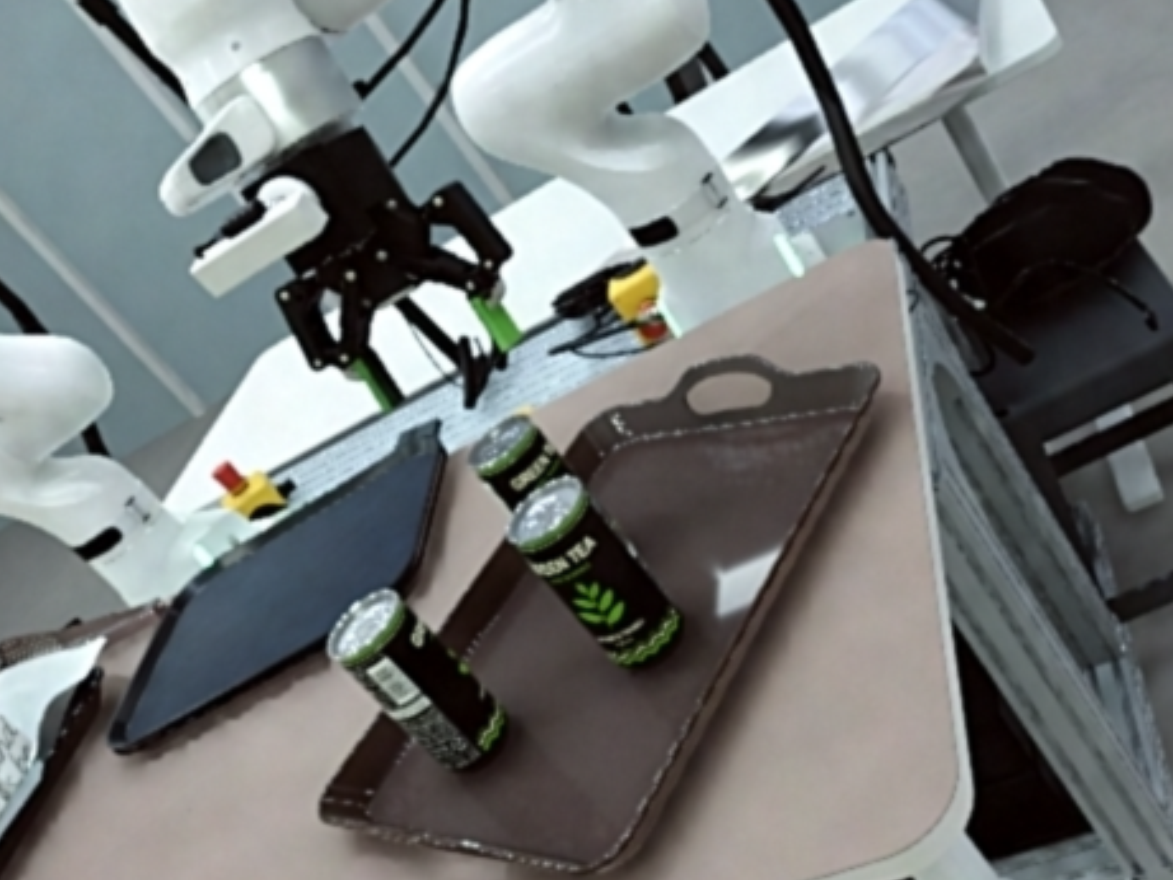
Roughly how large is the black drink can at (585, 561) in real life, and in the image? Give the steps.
True size: about 12.6 cm
Edge pixels: (531, 496), (667, 658)
Size in the image = sqrt((667 - 531)^2 + (658 - 496)^2) = 212 px
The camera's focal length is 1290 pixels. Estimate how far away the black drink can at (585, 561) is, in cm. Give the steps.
Depth = focal length * true size / size in the image = 1290 * 12.6 / 212 = 76.7 cm
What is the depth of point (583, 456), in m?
1.02
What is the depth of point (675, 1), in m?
1.11
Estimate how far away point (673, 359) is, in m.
1.10
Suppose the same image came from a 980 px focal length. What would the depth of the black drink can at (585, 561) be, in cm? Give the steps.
Depth = focal length * true size / size in the image = 980 * 12.6 / 212 = 58.2 cm
